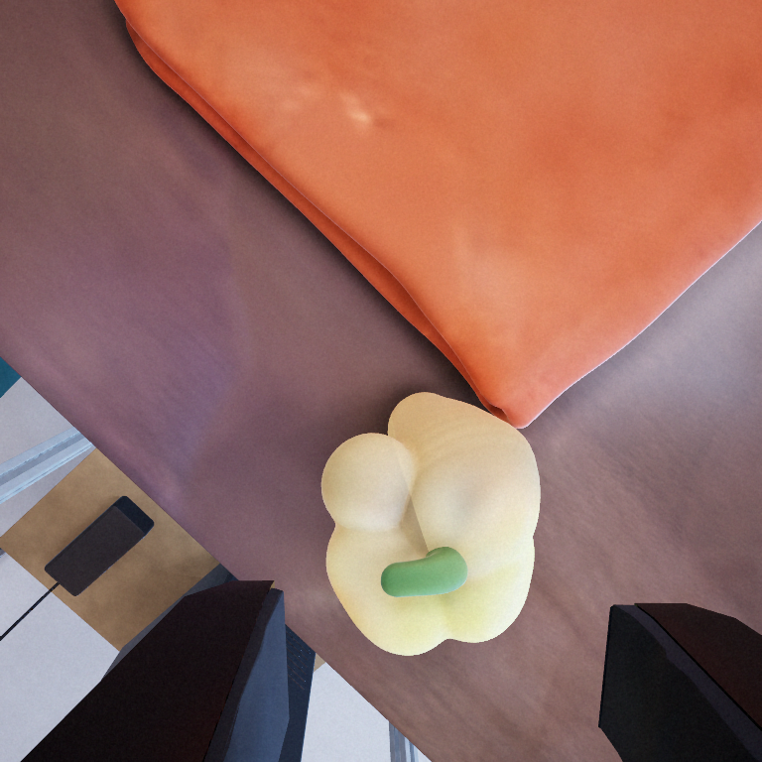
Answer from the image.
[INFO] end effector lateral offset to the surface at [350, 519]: 0.016 m to the left
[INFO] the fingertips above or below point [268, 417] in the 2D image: below
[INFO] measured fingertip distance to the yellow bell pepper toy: 0.030 m
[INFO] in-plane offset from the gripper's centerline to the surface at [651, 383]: 0.068 m to the right / 0.025 m up
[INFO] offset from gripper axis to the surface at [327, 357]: 0.025 m to the left / 0.033 m up
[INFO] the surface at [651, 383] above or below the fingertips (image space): above
